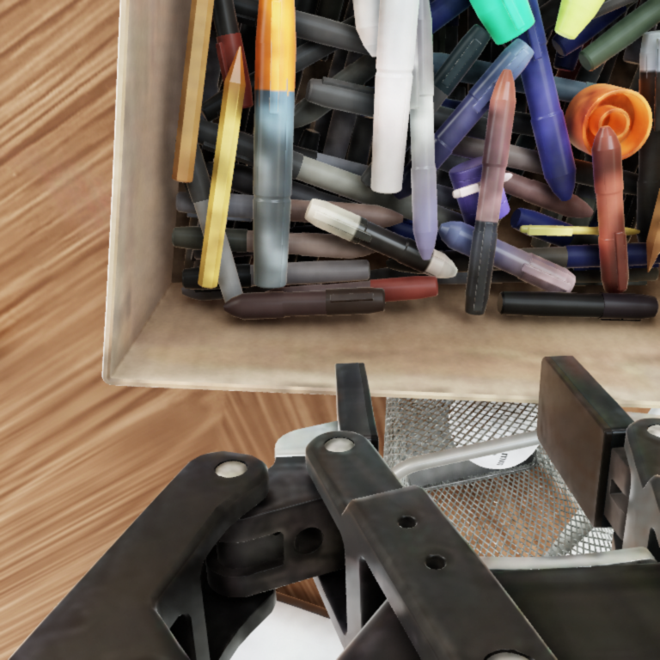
Q1. Alignment to the marker, two components please: lateral and vertical. Answer in centimeters. Number only. Use signs: + is right and down.
A1. (-1, -7)

Q2. How far from the tips of my gripper is the grey pen at (x=419, y=165)? Answer in centimeters. Number only.
A2. 11

Q3. How far must you still advance to be level with the grey orange highlighter at (x=272, y=82)? Answer in centimeters. Number only.
A3. 10

Q4. How should I move — left/right, up/down — so the gripper aims at the grey orange highlighter at (x=272, y=82)? Answer in centimeters. Number only. Use signs: + is right and down.
A4. (-4, -7)

Q5. If we only count the gripper's forward direction, how far is the marker from the fingertips? Answer in centimeters. Number only.
A5. 10

Q6. On which side, left or right, of the fingers is the surface at (x=107, y=509)?
A6. left

